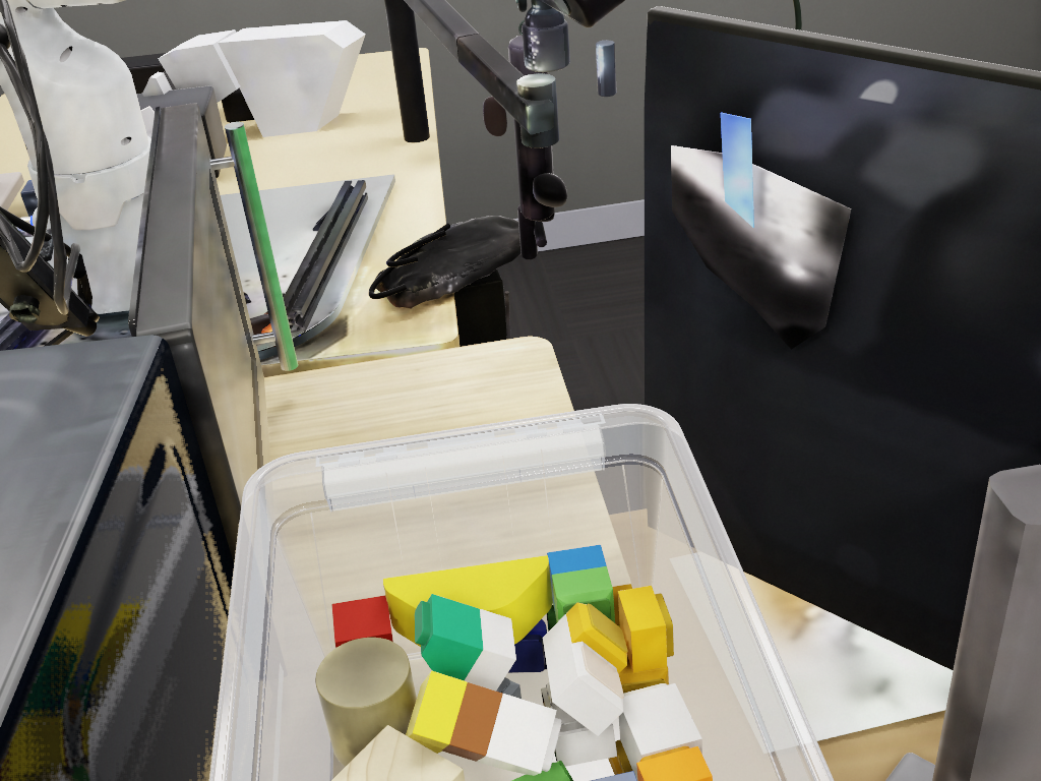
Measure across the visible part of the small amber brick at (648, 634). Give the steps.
Actual size: about 4.4 cm
Opposite edges: (640, 587), (654, 668)
Size in the image = sqrt((654 - 640)^2 + (668 - 587)^2) = 82 px
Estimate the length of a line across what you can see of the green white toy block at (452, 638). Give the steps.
Actual size: about 5.6 cm
Opposite edges: (414, 626), (516, 658)
Size in the image = sqrt((516 - 414)^2 + (658 - 626)^2) = 107 px
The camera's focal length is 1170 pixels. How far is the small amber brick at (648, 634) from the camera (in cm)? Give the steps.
Depth = focal length * actual size / size in the image = 1170 * 4.4 / 82 = 62.8 cm
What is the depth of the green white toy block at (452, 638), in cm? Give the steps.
Depth = focal length * actual size / size in the image = 1170 * 5.6 / 107 = 61.2 cm
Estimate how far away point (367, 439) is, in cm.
91.3
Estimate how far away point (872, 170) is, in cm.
53.1
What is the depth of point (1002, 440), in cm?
54.1
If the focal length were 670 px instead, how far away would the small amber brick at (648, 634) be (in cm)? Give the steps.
Depth = focal length * actual size / size in the image = 670 * 4.4 / 82 = 36.0 cm
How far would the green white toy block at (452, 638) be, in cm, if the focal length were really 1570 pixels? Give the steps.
Depth = focal length * actual size / size in the image = 1570 * 5.6 / 107 = 82.2 cm
